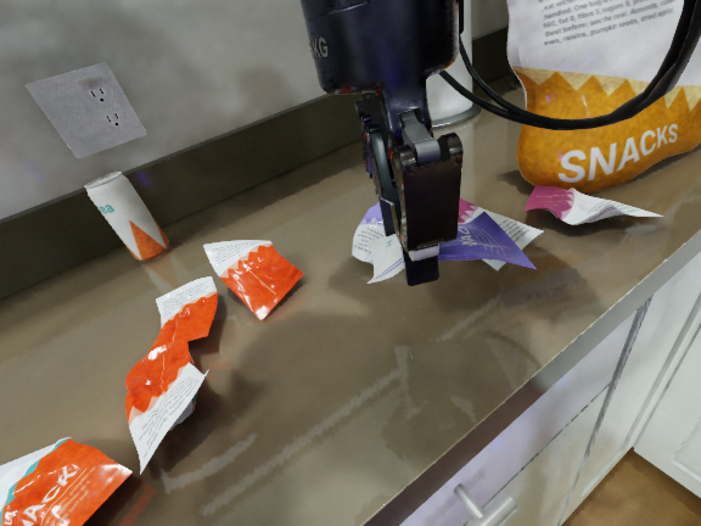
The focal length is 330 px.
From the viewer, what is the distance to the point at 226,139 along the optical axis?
61.6cm

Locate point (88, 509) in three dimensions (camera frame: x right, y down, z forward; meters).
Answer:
(-0.166, 0.155, 0.203)

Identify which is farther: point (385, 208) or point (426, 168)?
point (385, 208)

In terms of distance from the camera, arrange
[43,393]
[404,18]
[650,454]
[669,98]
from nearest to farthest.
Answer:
[404,18]
[43,393]
[669,98]
[650,454]

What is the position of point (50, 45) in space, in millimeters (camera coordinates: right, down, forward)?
(-441, -319, 470)

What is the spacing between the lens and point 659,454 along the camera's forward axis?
2.580ft

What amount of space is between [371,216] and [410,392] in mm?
190

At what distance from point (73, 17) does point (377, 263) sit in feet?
1.971

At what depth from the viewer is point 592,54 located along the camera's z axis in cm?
31.7

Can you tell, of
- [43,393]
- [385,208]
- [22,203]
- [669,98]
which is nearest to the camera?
[385,208]

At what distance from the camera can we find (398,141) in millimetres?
163

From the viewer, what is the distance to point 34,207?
20.46 inches

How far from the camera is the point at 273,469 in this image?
21.6 centimetres

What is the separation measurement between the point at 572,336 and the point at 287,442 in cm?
21.7

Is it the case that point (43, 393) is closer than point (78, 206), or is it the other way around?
point (43, 393)

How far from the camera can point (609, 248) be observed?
30.7 cm

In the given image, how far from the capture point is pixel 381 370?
0.258 metres

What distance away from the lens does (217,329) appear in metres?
0.342

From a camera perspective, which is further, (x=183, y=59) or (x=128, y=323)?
(x=183, y=59)

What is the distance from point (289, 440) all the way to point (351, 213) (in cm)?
32.0

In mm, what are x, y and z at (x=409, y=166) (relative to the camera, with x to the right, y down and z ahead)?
(24, -41, 140)

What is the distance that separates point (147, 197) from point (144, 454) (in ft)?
1.612

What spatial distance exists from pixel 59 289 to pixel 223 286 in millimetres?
323
